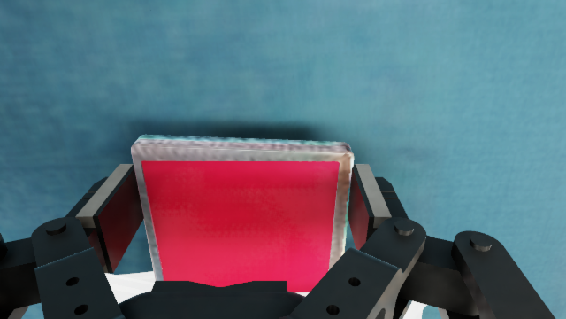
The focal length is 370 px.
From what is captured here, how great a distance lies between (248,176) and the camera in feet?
0.451

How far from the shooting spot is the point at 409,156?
0.172 m

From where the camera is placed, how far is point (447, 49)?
0.494 feet

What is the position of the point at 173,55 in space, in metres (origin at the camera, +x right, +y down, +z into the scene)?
(-0.045, -0.042, 0.149)

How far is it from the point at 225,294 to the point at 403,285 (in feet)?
0.166

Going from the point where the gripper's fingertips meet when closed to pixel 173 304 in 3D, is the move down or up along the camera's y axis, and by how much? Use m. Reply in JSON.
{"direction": "down", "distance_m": 0.023}

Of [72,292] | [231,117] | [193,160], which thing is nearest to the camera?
[72,292]

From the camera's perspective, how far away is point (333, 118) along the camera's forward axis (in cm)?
16.3

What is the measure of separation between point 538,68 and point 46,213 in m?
0.236

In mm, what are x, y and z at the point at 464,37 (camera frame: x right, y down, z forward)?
(74, -49, 149)

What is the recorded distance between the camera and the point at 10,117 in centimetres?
16.0

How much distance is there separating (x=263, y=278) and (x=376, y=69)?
0.102 metres

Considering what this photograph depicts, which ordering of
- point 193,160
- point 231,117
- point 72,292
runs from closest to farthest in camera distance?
point 72,292 < point 193,160 < point 231,117

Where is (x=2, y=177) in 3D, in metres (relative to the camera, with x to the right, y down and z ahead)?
(-0.132, 0.009, 0.173)

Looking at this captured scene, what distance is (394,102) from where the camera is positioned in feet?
0.525

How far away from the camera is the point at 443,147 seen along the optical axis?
0.559ft

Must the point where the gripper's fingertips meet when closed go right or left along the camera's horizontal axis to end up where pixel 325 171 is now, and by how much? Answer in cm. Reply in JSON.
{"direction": "right", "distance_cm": 3.0}

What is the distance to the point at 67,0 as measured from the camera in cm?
14.0

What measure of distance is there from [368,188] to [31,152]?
0.151m

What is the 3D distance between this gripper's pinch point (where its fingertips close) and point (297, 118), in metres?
0.037

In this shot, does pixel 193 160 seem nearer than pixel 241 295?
No

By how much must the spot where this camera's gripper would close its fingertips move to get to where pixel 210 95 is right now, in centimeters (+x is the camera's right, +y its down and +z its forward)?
(-1.6, -3.6, 0.8)

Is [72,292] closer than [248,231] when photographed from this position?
Yes

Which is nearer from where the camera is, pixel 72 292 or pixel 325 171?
pixel 72 292

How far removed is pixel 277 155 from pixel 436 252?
6.1 centimetres

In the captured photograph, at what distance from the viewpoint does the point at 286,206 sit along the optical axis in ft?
0.471

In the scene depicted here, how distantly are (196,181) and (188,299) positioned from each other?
63 millimetres
